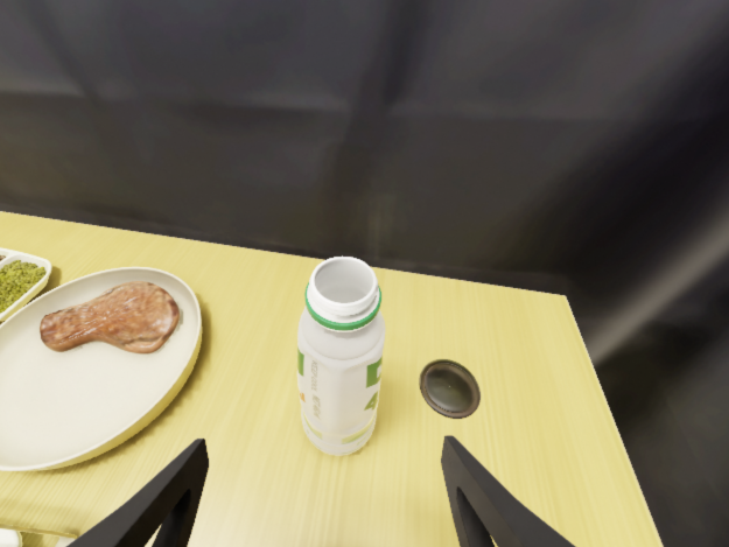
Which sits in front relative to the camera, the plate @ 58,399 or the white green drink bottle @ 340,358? white green drink bottle
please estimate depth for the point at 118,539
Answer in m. 0.072
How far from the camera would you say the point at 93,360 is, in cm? 31.5
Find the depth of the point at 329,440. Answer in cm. 25.9
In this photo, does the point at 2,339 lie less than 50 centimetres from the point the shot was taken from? yes
